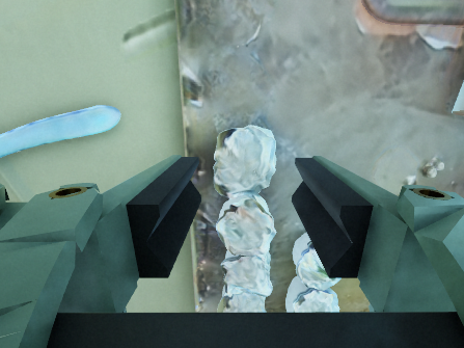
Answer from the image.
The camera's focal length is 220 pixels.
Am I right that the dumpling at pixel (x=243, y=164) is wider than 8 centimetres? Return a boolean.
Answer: false
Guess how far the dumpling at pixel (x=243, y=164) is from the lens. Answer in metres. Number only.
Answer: 0.116
